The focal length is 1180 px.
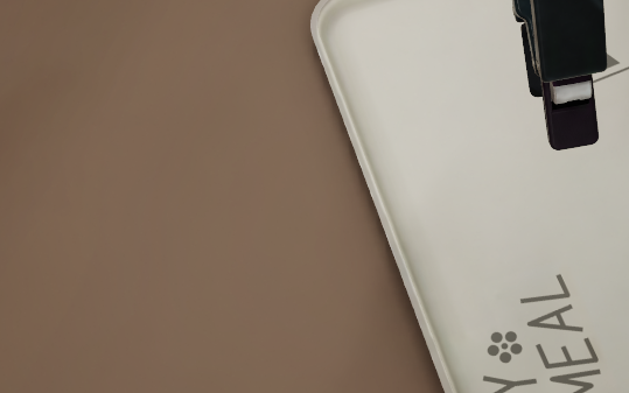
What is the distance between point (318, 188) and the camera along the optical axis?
74.2 cm

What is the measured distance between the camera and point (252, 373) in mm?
691

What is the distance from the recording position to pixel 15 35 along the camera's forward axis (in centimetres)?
80.9

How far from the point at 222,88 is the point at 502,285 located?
0.744ft

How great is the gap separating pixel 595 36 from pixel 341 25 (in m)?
0.341

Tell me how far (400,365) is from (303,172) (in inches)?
5.57

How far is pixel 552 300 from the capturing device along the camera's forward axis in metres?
0.695

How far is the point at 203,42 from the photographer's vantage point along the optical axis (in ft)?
2.613

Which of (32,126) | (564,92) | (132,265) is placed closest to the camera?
(564,92)

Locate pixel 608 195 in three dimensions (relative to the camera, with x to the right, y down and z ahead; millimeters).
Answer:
(181, -1, 723)

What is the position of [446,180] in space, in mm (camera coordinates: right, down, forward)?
(82, -10, 735)

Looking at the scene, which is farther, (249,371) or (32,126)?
(32,126)

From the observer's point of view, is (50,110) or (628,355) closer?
(628,355)

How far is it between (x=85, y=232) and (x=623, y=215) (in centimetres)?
33.3

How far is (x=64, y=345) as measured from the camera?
0.707m

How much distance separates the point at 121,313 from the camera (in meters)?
0.714

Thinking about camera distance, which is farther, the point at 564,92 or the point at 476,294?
the point at 476,294

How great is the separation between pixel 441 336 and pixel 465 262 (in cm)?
5.0

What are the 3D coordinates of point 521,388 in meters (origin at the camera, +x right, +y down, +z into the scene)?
(0.118, 0.110, 0.673)

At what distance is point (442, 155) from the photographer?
74.3 cm

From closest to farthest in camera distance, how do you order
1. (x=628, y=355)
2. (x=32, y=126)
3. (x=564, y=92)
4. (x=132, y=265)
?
(x=564, y=92) < (x=628, y=355) < (x=132, y=265) < (x=32, y=126)

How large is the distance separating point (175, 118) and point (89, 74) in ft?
0.230

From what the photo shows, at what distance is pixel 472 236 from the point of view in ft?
2.353
